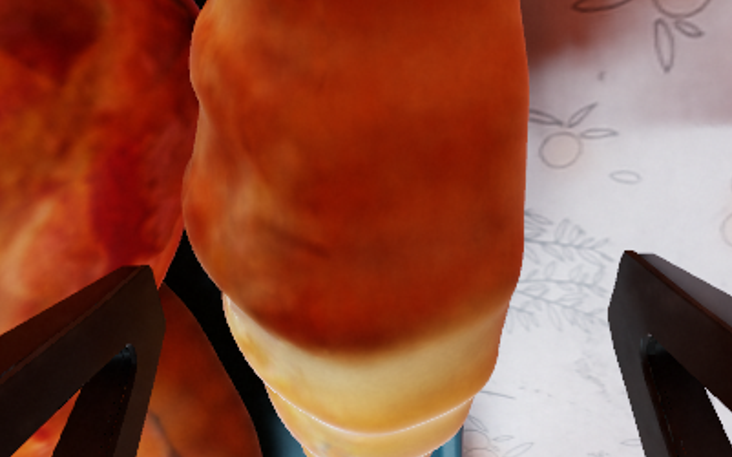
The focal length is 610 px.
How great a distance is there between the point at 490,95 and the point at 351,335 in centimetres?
3.4

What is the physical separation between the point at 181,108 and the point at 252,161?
3.4cm

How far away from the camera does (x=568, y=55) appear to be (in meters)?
0.12

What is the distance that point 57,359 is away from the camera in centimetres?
7.3

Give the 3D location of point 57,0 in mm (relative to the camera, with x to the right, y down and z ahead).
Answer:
(-47, -35, 91)

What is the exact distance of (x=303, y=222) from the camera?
7.3 centimetres

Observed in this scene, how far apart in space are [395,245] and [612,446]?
0.12m

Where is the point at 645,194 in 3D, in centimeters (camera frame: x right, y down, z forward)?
(5.9, -0.7, 12.8)

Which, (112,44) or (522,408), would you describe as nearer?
(112,44)

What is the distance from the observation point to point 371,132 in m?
0.07

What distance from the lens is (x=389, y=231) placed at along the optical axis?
7.3 cm

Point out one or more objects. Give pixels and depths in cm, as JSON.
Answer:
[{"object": "elongated ridged bread", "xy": [300, 86], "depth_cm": 7.0}]

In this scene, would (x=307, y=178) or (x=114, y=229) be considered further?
(x=114, y=229)

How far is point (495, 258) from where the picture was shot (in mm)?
82

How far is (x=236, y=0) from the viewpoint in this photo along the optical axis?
0.08 meters

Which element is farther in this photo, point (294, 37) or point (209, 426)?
point (209, 426)

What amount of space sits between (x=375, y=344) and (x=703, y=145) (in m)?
0.09

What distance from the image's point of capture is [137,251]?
110 mm
